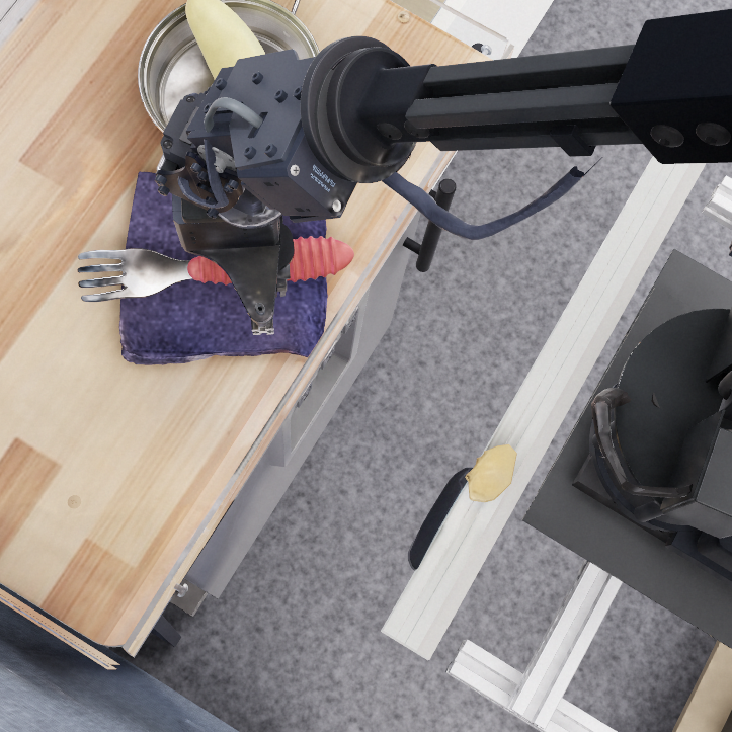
<question>How far is the spot at (303, 495) beyond the fork at (150, 265) as seen from the camera (meters)? Leave out the unit.</question>
<answer>0.611</answer>
<question>the depth at the spot at (61, 504) (meters)? Leave out the unit.</question>
<answer>0.628</answer>
<question>Quick one: depth of the spot at (90, 155) (meters)? Leave out the unit.</question>
<answer>0.675</answer>
<question>Check whether the distance from the camera to the spot at (631, 418) exceeds 1.2 m.</question>
<answer>Nope</answer>
<question>So how far is the fork at (150, 265) from the spot at (298, 101) (meters)? Leave out the unit.</question>
<answer>0.232</answer>
<question>How far is the spot at (90, 155) located from the spot at (631, 418) (meters)? Leave out the unit.</question>
<answer>0.334</answer>
